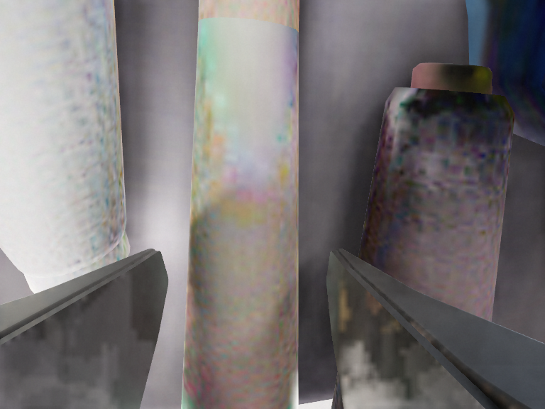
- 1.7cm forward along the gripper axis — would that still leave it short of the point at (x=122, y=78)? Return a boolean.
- true
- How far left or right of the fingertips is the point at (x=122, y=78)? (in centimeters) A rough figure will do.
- 3cm to the left to line up with the point at (x=122, y=78).
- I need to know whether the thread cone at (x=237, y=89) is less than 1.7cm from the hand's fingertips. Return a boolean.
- false
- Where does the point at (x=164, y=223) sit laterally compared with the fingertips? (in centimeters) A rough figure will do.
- 2cm to the left, approximately.
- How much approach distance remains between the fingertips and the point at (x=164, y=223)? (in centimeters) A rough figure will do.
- Around 2cm forward.
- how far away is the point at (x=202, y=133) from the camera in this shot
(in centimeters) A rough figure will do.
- 9cm, roughly.
